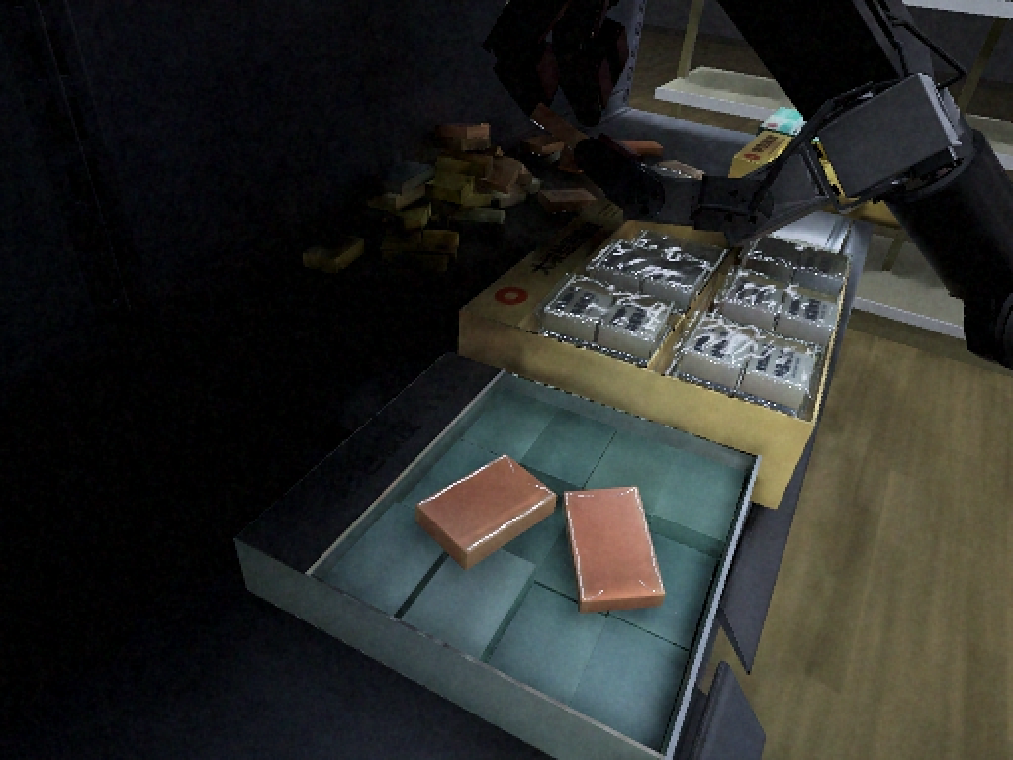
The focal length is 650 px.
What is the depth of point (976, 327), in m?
0.39
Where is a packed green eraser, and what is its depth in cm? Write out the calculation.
Position in the image: (699, 497)
Edges: (662, 490), (733, 515)
Span in pixels = √((733 − 662)² + (515 − 490)²) = 75 px
Real span ≈ 2.7 cm
Depth = focal length × real span ÷ span in pixels = 650 × 2.7 ÷ 75 = 23.4 cm
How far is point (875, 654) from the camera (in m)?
1.27
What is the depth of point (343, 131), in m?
0.41
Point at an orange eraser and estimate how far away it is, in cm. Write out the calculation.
Position in the image: (452, 511)
Edges: (435, 541), (533, 475)
Span in pixels = √((533 − 435)² + (541 − 475)²) = 118 px
Real span ≈ 4.3 cm
Depth = focal length × real span ÷ span in pixels = 650 × 4.3 ÷ 118 = 23.7 cm
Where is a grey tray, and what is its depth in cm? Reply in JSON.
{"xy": [416, 432], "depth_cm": 25.2}
